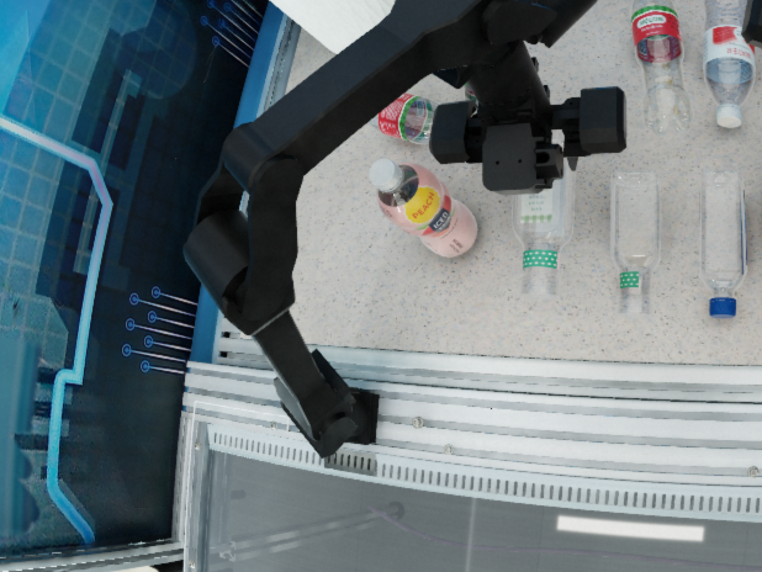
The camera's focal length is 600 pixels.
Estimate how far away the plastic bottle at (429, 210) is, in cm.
65.0
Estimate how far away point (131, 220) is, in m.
0.757
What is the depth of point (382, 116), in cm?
76.7
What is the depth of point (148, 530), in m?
0.764
